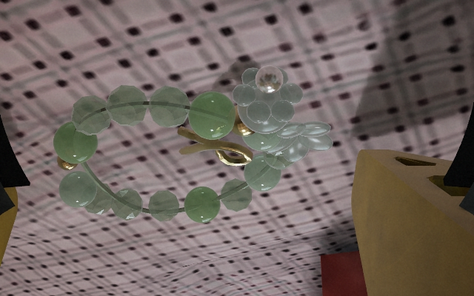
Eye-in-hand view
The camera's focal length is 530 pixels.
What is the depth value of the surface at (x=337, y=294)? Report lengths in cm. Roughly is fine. Roughly 15 centimeters.
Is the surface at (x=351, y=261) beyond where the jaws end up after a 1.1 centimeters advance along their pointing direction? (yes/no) yes
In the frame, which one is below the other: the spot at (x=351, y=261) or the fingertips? In the frame, the spot at (x=351, y=261) is below the fingertips.
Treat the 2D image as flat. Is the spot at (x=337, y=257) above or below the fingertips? The spot at (x=337, y=257) appears below the fingertips in the 2D image.
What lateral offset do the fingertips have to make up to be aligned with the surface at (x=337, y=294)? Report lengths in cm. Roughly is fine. Estimate: 4 centimeters right.
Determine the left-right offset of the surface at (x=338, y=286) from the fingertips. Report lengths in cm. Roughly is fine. It's 4 centimeters right.
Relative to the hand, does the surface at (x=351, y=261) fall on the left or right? Looks like right.
